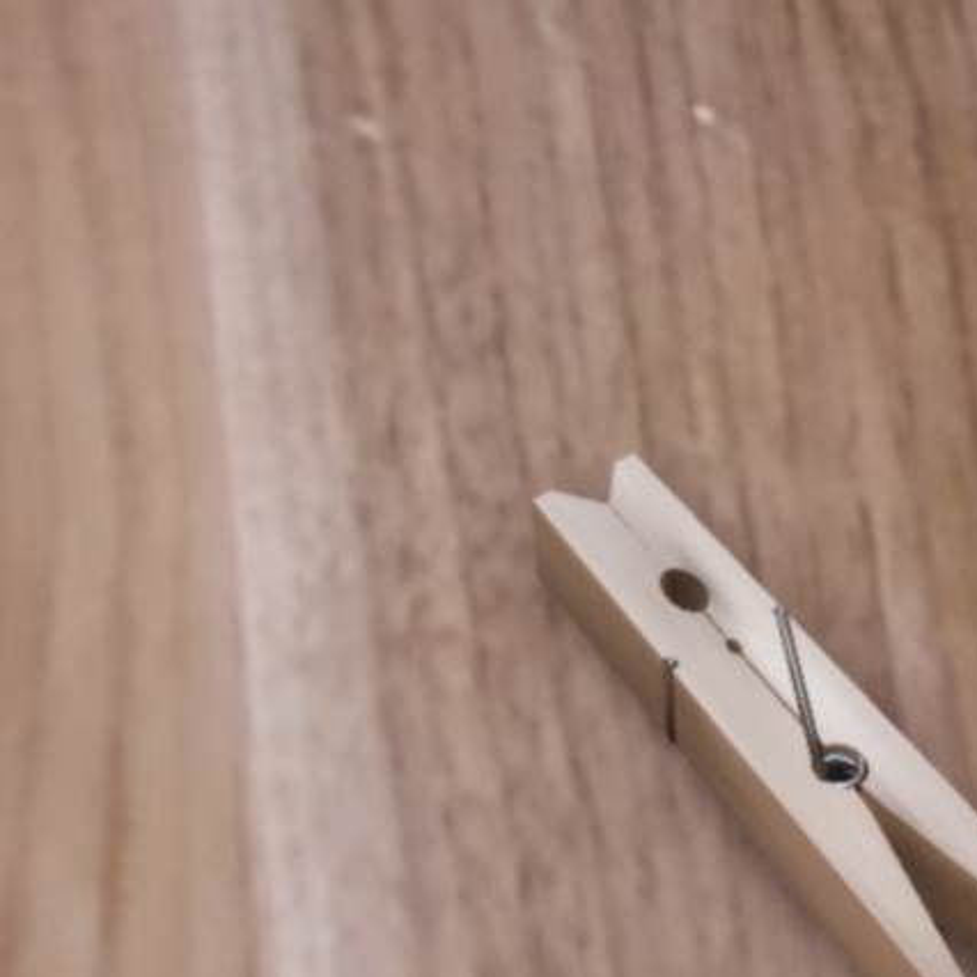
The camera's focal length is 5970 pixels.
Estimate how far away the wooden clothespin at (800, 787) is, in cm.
52.8
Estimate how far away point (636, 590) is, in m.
0.512
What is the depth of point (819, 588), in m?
0.525
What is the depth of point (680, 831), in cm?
50.5
